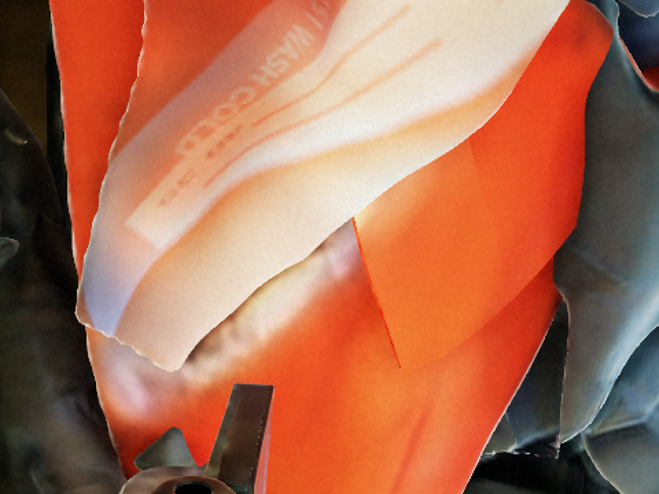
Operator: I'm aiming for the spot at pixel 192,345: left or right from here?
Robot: left
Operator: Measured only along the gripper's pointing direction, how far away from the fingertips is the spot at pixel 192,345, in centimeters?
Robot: 10.1 cm
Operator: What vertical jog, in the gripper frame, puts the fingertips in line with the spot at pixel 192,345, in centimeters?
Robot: down 2.4 cm
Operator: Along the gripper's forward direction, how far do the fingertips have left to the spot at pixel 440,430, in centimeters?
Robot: 11.8 cm
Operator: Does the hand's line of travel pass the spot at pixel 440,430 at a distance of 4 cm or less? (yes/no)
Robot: no
